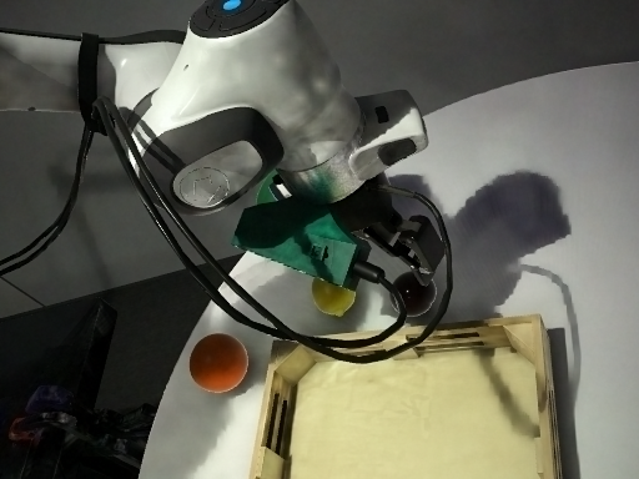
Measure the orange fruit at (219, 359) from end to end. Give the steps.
Physical size ~ 7.0 cm
Edges: (219, 333), (219, 392)
Apparent size = 392 - 333 = 59 px
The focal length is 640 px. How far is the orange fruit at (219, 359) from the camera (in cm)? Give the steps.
Distance from the camera = focal length * physical size / apparent size = 640 * 7.0 / 59 = 75.9 cm
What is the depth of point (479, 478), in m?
0.608
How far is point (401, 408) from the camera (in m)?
0.683
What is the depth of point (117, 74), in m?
0.528
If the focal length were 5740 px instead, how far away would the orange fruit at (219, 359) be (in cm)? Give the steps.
Distance from the camera = focal length * physical size / apparent size = 5740 * 7.0 / 59 = 681.0 cm
